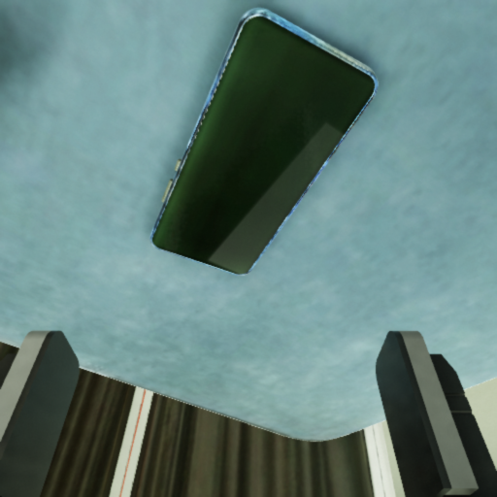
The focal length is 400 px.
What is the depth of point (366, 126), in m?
0.221
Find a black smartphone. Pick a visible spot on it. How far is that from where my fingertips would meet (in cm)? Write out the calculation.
Where the fingertips would meet: pixel (227, 329), depth ≈ 11.4 cm
Black smartphone: pixel (276, 86), depth ≈ 19.7 cm
Ahead = object depth - fingertip depth = 19.7 - 11.4 = 8.3 cm
Right of the fingertips ≈ 2.0 cm
Down from the fingertips ≈ -10.3 cm
Total distance = √(ahead² + right² + down²) = √(8.3² + 2.0² + (-10.3)²) = 13.4 cm
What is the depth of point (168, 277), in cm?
31.1
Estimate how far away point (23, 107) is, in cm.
21.6
